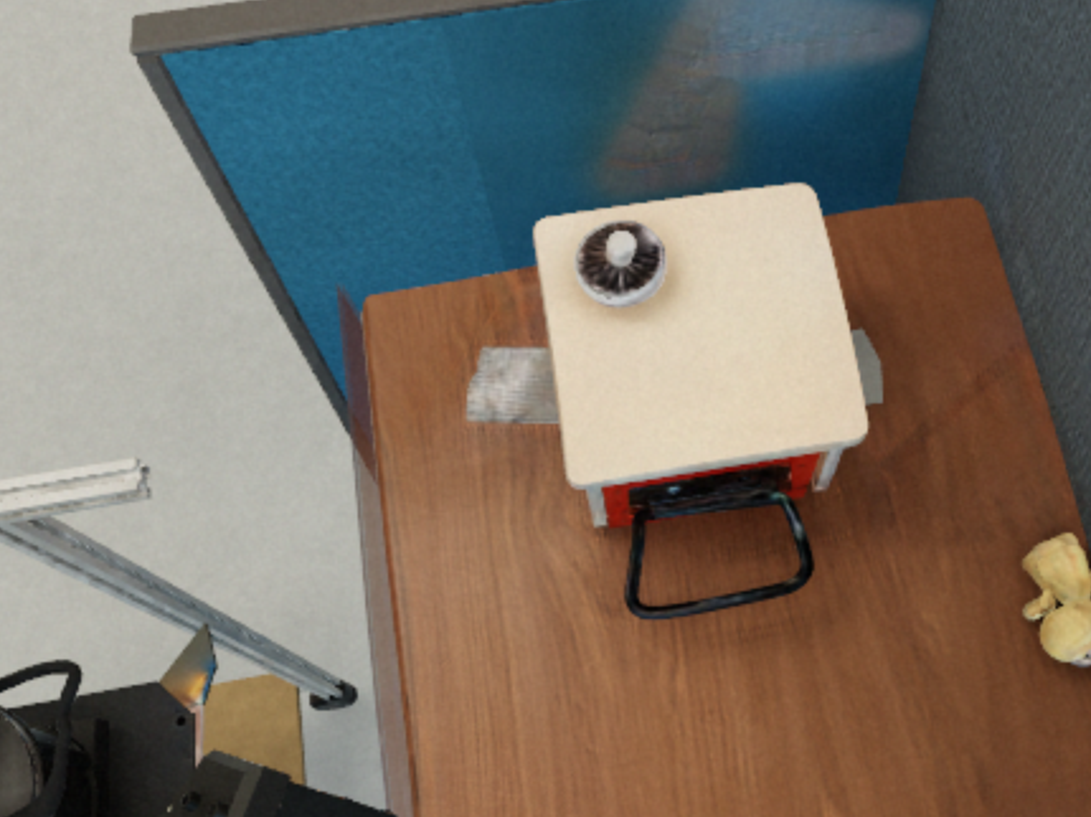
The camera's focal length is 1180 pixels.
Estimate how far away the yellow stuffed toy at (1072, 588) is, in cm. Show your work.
Physical span ≈ 7.3 cm
Edges: (1067, 533), (1081, 666)
Span in the image = √((1081 − 1067)² + (666 − 533)²) = 134 px
Depth = focal length × physical span / span in the image = 1180 × 7.3 / 134 = 64.3 cm
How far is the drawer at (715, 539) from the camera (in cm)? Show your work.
Physical span ≈ 9.4 cm
Edges: (629, 554), (804, 525)
Span in the image = √((804 − 629)² + (554 − 525)²) = 177 px
Depth = focal length × physical span / span in the image = 1180 × 9.4 / 177 = 62.7 cm
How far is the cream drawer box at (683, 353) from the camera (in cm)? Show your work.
Physical span ≈ 15.3 cm
Edges: (553, 375), (849, 327)
Span in the image = √((849 − 553)² + (375 − 327)²) = 300 px
Depth = focal length × physical span / span in the image = 1180 × 15.3 / 300 = 60.2 cm
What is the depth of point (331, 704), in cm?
136.9
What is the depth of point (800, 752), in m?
0.631
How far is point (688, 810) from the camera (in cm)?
61.9
